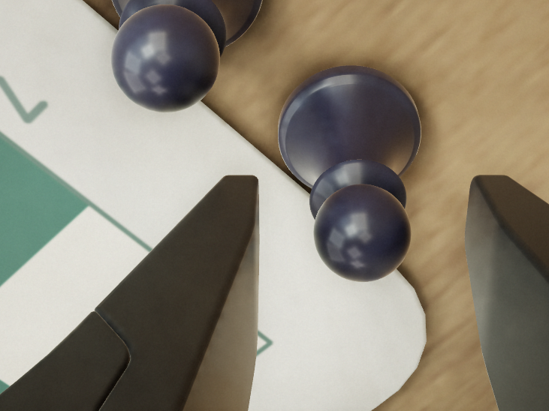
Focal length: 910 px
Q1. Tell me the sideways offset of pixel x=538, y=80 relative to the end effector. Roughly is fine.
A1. 3 cm right

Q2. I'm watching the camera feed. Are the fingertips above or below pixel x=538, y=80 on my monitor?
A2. below

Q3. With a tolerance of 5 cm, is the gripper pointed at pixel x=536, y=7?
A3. yes

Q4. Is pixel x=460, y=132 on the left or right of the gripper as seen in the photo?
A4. right

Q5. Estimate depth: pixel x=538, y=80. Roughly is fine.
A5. 13 cm

